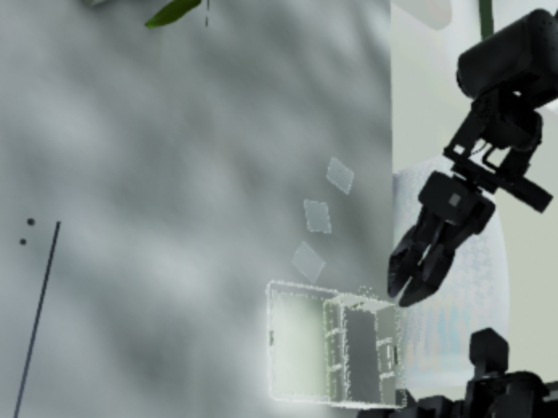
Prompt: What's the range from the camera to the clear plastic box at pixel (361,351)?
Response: 110.2 cm

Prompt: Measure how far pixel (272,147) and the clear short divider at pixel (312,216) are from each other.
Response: 12.6 cm

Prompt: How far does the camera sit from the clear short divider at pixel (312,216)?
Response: 113.9 cm

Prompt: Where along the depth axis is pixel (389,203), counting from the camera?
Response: 127.5 cm

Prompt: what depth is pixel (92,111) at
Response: 95.3 cm

